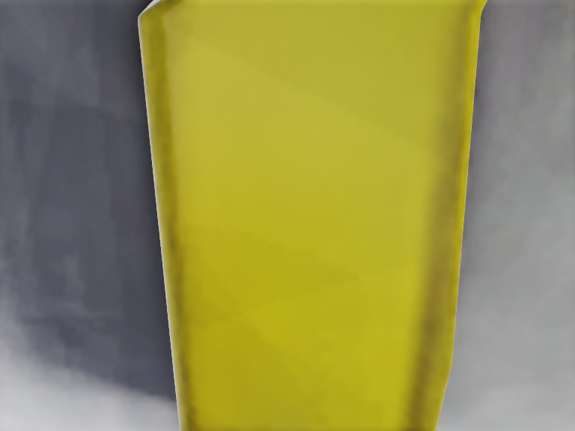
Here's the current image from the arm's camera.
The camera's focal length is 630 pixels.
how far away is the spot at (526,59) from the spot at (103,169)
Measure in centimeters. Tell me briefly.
I'd say 5.2 cm.
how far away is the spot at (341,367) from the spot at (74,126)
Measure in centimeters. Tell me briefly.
I'd say 4.2 cm.
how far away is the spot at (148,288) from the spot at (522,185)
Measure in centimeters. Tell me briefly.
I'd say 5.3 cm.
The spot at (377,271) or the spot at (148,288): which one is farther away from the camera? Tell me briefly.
I think the spot at (148,288).
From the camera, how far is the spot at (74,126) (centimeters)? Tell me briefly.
That's 7.7 cm.
